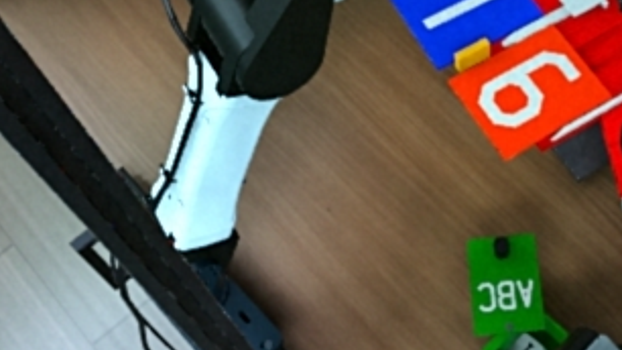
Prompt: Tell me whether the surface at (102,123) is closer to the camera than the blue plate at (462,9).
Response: No

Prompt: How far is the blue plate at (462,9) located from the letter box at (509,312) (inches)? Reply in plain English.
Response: The distance of the blue plate at (462,9) from the letter box at (509,312) is about 12.3 inches.

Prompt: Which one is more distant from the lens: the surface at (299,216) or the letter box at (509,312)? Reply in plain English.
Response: Seen from the camera, of the surface at (299,216) and the letter box at (509,312) the further one is the surface at (299,216).

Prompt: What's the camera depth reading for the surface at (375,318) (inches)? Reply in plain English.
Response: From where the picture was taken, the surface at (375,318) is about 39.4 inches away.

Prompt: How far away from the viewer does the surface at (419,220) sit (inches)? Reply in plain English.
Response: The camera's distance to the surface at (419,220) comes out to 40.9 inches.

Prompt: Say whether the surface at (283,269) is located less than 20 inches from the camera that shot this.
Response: No

